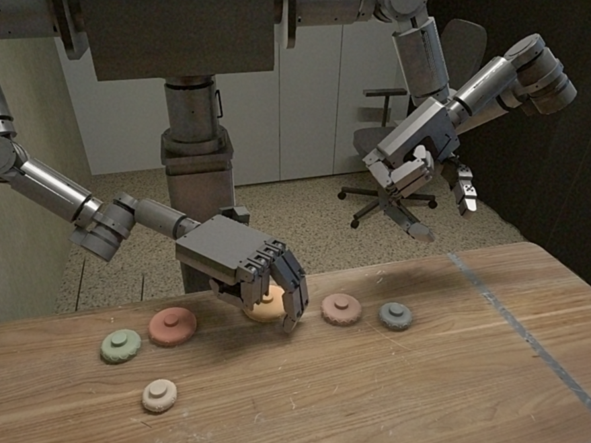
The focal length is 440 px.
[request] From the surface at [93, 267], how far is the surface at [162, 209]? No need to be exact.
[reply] About 1.79 m.
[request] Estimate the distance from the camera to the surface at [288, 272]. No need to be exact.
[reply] About 0.73 m.
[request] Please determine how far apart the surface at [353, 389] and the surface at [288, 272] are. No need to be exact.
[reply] About 0.21 m.
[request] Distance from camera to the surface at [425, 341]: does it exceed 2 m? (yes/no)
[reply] No.
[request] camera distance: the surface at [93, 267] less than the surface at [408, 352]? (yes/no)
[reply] No.
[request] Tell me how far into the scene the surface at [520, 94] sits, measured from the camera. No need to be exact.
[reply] About 0.78 m.
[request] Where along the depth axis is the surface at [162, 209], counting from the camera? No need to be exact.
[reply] About 0.78 m.
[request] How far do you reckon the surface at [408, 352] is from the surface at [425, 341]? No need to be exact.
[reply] About 0.05 m.
